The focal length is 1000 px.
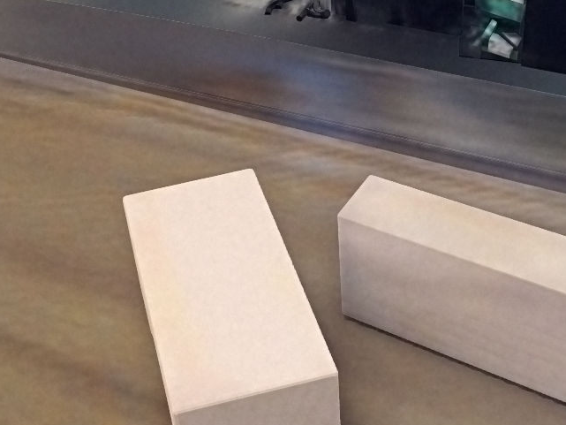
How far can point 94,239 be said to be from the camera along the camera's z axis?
0.25 meters

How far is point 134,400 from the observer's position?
208mm

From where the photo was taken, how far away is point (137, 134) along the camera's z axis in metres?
0.28

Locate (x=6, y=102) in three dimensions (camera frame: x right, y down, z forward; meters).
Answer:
(-0.084, -0.033, 0.300)

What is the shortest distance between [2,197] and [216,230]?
0.285ft

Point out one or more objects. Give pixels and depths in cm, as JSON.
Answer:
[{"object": "wooden block", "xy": [396, 249], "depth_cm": 20.0}]

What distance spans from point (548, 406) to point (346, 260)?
4.9 centimetres

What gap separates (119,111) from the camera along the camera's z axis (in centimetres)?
29.2

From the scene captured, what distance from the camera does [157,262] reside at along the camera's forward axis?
19.6cm

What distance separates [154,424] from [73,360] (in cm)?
2.7

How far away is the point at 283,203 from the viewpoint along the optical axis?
10.02 inches

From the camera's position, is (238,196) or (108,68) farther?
(108,68)

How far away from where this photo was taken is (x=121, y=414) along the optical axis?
0.21 m

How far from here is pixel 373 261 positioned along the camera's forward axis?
0.676 ft

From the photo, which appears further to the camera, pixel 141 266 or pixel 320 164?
pixel 320 164

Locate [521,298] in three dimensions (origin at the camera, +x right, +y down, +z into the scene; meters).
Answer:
(0.045, 0.016, 0.190)
